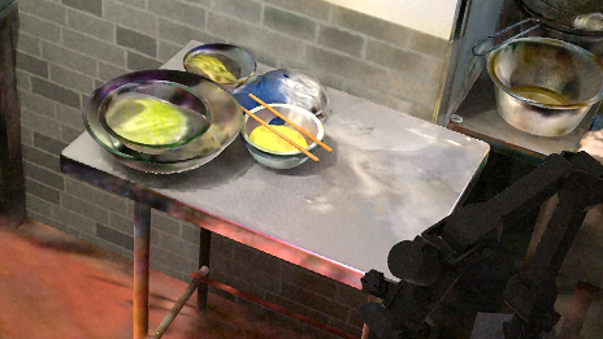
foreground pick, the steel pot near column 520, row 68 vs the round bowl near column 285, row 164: the round bowl
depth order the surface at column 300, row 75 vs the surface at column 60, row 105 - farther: the surface at column 60, row 105
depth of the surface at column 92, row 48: 2.69 m
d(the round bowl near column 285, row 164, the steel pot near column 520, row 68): 0.69 m
